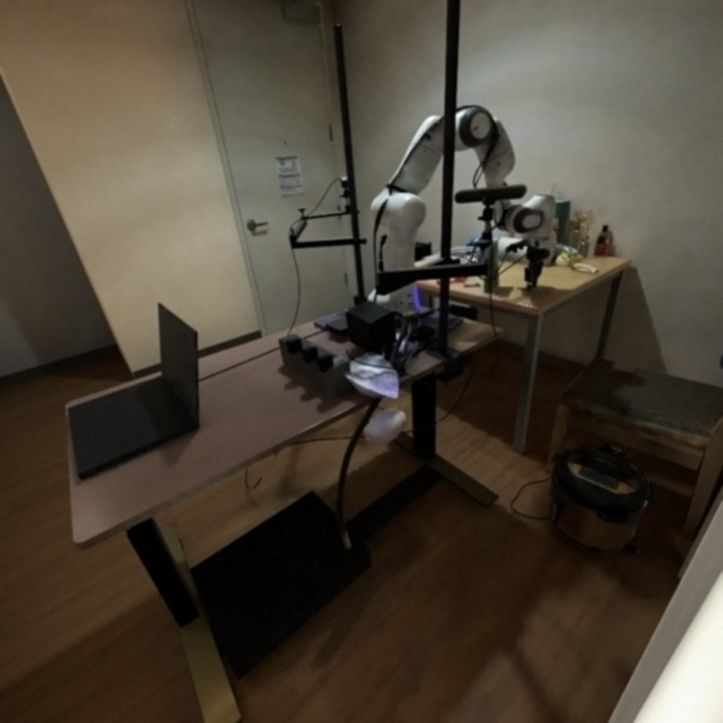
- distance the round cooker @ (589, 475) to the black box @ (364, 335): 0.89m
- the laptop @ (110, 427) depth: 0.87m
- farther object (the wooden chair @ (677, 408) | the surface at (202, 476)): The wooden chair @ (677, 408)
